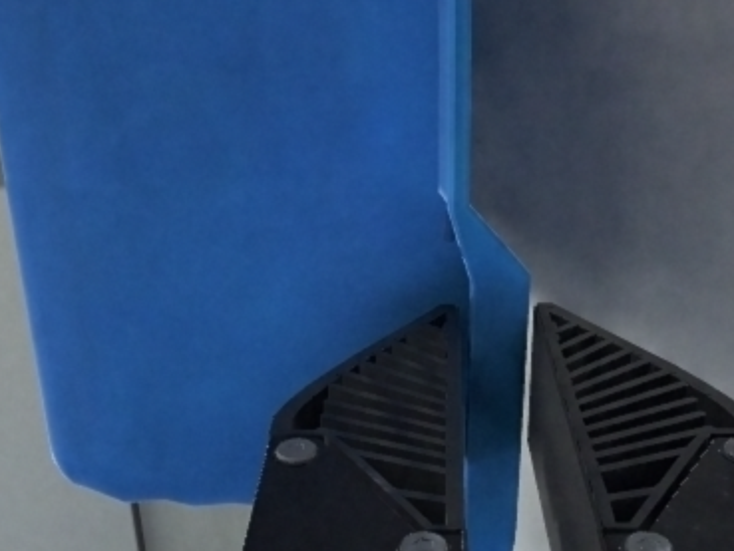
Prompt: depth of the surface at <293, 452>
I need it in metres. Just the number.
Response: 0.125

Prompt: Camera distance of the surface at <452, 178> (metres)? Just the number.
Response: 0.148

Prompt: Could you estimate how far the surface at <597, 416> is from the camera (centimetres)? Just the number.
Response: 13.3

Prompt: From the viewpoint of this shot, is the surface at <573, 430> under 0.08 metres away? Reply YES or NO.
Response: NO

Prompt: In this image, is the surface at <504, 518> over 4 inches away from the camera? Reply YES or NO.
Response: YES

